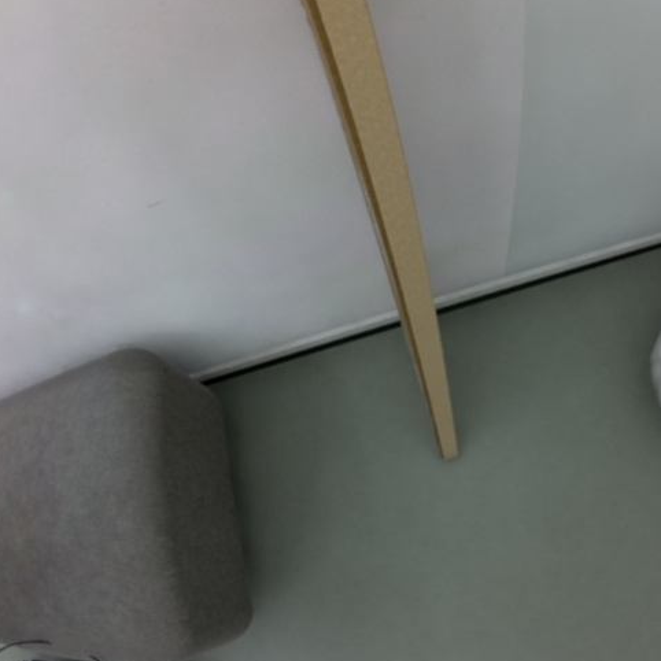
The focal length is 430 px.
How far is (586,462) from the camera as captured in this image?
2.341 ft

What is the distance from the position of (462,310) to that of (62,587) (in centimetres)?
94.8

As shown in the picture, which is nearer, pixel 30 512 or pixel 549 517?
pixel 30 512

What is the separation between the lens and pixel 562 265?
83.8cm

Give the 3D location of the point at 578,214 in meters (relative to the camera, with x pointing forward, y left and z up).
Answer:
(0.710, -0.473, 0.228)

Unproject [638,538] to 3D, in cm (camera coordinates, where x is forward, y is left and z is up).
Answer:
(61.2, -59.4, -40.7)

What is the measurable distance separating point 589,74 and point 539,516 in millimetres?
762

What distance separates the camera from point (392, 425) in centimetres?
86.4

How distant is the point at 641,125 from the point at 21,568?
1.27 metres

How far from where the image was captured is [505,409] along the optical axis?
812mm

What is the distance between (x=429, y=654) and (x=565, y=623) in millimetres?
268

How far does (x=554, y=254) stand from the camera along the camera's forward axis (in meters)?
0.82

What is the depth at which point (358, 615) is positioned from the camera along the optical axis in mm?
708

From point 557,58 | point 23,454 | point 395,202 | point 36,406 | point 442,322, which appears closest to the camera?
point 395,202

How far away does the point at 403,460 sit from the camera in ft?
2.71

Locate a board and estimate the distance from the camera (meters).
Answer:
(335,8), 0.200 meters

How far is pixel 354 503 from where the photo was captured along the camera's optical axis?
81.3 cm

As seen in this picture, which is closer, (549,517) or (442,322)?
(549,517)
